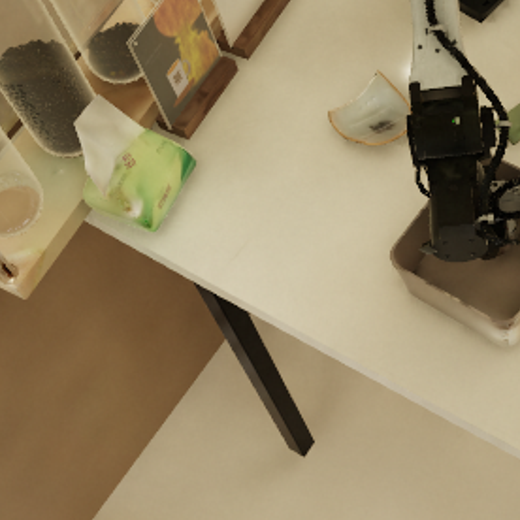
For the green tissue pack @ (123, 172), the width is 0.5 feet.
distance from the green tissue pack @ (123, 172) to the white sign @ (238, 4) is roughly 1.0 feet
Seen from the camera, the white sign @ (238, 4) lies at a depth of 5.3 feet.
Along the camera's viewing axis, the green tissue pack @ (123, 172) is 5.0 feet out.
